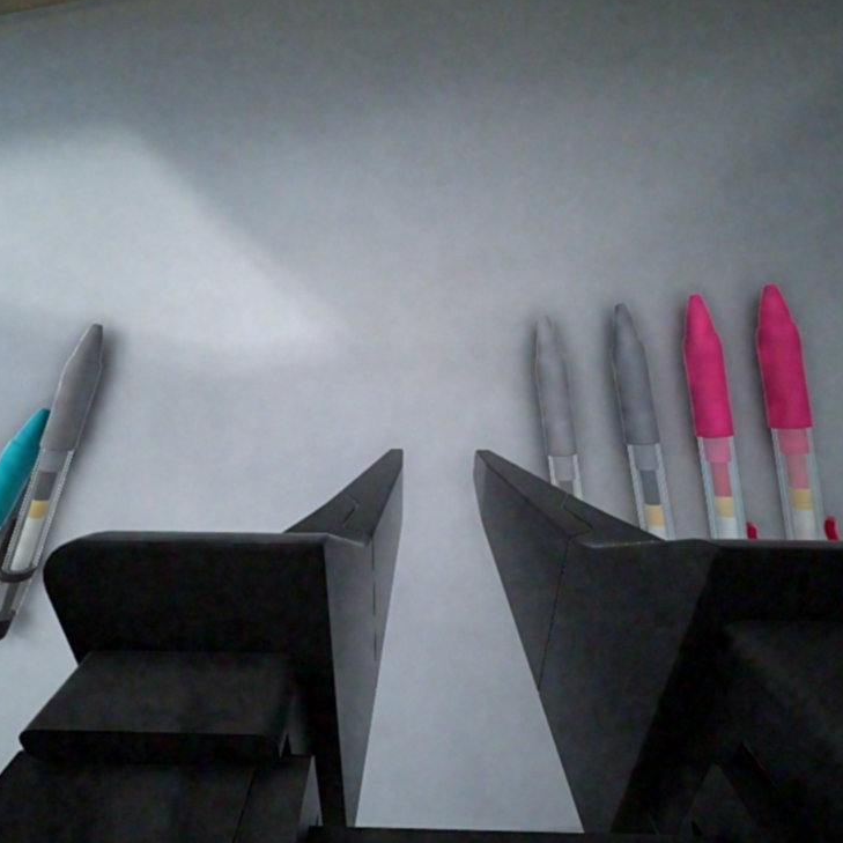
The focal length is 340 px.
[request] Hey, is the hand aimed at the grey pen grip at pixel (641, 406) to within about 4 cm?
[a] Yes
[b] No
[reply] b
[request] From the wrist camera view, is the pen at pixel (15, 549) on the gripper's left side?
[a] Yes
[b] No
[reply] a
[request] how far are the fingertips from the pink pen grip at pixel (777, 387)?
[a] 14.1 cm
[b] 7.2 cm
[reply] a
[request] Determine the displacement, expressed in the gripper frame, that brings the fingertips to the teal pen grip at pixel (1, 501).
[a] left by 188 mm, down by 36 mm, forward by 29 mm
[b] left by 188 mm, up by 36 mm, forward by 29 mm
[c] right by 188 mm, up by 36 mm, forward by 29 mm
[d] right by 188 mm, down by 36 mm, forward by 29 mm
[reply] a
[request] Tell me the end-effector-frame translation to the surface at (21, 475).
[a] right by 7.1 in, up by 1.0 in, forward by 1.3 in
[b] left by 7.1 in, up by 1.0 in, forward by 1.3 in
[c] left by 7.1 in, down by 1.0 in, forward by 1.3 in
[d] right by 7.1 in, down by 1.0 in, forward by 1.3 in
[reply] c
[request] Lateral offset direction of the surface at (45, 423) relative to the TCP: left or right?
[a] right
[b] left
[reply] b
